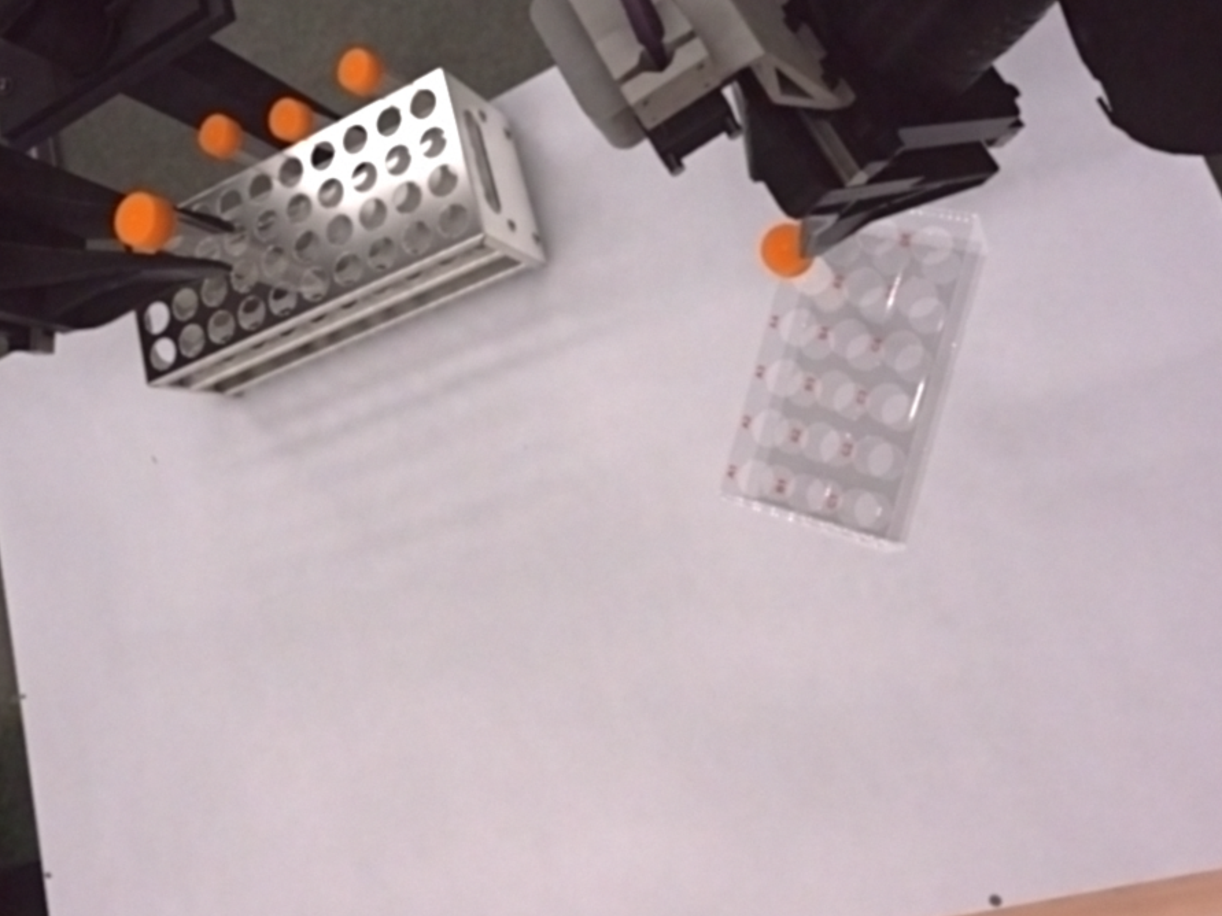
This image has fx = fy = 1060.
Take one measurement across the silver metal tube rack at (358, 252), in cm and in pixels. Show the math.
Real span ~ 26.2 cm
Opposite edges: (135, 319), (516, 157)
Apparent span = sqrt((516 - 135)**2 + (319 - 157)**2) = 414 px
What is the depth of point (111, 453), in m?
0.748
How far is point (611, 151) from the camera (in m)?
0.613
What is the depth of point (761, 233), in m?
0.569
